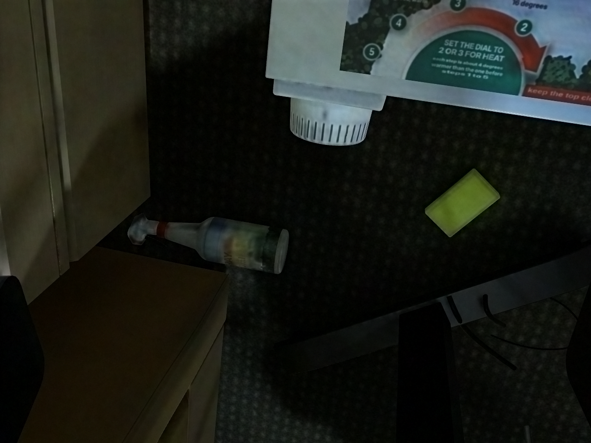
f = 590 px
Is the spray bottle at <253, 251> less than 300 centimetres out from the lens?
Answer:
Yes
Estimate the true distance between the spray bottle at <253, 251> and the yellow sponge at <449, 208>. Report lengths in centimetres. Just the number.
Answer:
35.8
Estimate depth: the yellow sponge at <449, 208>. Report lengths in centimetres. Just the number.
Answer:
102.8
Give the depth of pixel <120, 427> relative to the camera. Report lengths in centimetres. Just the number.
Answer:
69.0
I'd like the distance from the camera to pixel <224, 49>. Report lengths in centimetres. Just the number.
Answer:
101.4
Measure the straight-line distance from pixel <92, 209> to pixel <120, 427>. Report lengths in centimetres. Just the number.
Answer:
31.6
